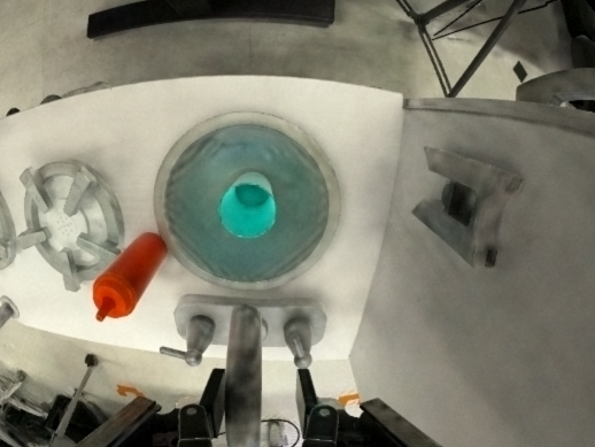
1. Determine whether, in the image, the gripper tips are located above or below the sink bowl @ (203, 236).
below
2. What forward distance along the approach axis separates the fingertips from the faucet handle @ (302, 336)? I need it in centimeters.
10.2
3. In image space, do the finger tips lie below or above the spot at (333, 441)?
above
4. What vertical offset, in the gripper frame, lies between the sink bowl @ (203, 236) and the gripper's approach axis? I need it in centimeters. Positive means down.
-7.4
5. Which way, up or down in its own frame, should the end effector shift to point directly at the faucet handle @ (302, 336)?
down
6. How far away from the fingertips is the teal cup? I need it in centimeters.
19.2
